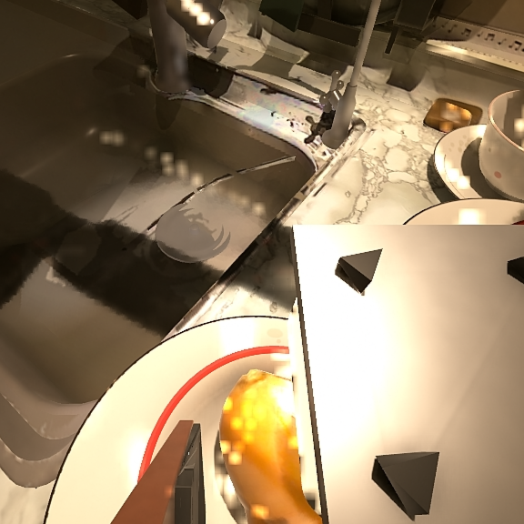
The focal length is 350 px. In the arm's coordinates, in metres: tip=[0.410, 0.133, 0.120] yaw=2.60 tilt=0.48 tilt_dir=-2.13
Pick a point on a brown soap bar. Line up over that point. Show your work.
Brown soap bar: at (452, 114)
Spot straight below the gripper: (279, 476)
Offset right in the image ≈ 0.221 m
Offset up in the image ≈ 0.330 m
Image right, in the arm's axes = (cos(yaw), sin(yaw)) = (cos(2.60), sin(2.60)) = (-0.857, 0.516)
Image up, in the arm's axes = (-sin(yaw), cos(yaw)) = (-0.516, -0.857)
Move = offset right × image right + offset up × image up = 0.221 × (-0.857, 0.516) + 0.330 × (-0.516, -0.857) = (-0.360, -0.169) m
Goal = tip + move = (0.410, 0.133) + (-0.360, -0.169) = (0.050, -0.036) m
Distance to move = √((-0.360)² + (-0.169)²) = 0.398 m
Lined up already (within 0.02 m)? 0.398 ≥ 0.02, so no
